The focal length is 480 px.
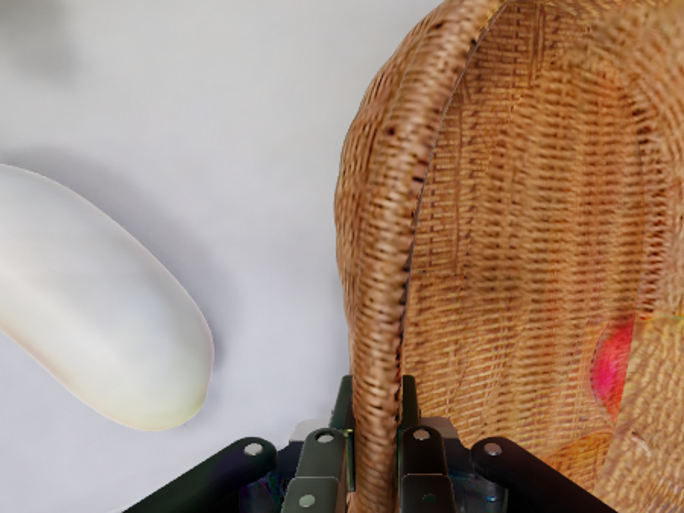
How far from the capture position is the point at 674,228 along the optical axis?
258mm

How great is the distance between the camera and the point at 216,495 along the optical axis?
0.398ft

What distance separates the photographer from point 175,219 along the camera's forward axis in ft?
0.82

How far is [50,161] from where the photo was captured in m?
0.23

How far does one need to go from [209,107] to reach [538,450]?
0.26m

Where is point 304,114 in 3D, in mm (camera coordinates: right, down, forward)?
(-18, -77, 262)

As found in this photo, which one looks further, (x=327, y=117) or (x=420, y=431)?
(x=327, y=117)

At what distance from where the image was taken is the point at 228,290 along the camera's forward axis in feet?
0.88

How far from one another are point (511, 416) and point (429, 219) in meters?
0.12

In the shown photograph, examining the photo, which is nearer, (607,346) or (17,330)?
(17,330)

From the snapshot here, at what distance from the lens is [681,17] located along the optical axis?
0.21 metres

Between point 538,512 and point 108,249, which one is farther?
point 108,249

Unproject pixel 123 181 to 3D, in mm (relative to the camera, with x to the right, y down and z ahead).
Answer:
(-102, -36, 241)

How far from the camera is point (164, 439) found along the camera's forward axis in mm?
271

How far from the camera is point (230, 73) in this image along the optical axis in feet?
0.81

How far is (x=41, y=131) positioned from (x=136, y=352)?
0.366 feet

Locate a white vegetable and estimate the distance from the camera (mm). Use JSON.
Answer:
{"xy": [73, 264], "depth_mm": 189}

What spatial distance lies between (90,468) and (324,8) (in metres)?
0.27
